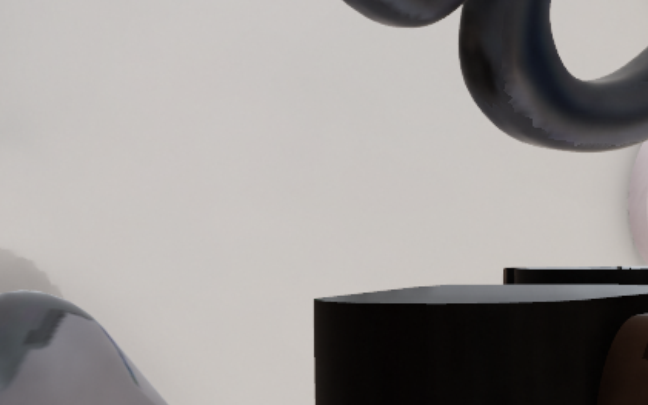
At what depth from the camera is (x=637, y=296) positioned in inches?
2.07

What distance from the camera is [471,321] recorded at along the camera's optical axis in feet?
0.15

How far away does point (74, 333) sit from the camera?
0.906 feet

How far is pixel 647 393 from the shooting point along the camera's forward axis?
48 mm

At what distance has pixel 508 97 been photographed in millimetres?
105

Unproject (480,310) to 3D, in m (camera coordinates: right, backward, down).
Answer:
(0.006, -0.045, 0.004)

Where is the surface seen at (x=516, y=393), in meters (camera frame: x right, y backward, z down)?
(0.007, -0.045, 0.007)

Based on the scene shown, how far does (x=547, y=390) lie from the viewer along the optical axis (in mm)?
46

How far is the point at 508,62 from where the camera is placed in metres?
0.10

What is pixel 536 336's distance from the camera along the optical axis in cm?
4.6

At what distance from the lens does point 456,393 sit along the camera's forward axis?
0.04m
